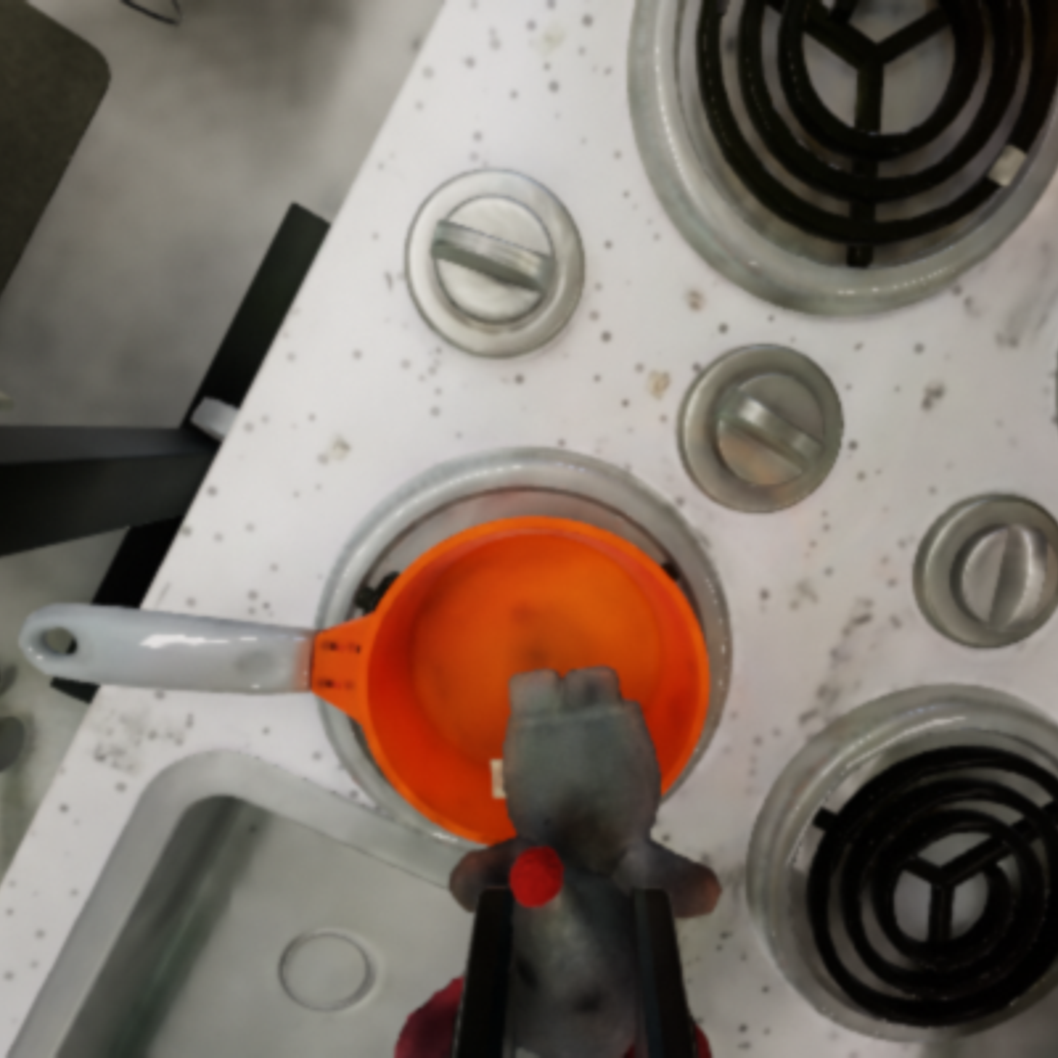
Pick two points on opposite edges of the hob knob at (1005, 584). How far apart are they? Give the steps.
Real span ≈ 3.4 cm
Edge pixels: (1005, 523), (1005, 632)
Span in pixels = 632 − 523 = 109 px
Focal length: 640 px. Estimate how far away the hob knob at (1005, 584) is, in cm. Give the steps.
Distance from the camera = focal length × real span / span in pixels = 640 × 3.4 / 109 = 20.0 cm
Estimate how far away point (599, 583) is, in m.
0.18
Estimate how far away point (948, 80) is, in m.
0.19
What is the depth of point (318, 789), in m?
0.21
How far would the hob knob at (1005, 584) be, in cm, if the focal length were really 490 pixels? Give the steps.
Distance from the camera = focal length × real span / span in pixels = 490 × 3.4 / 109 = 15.3 cm
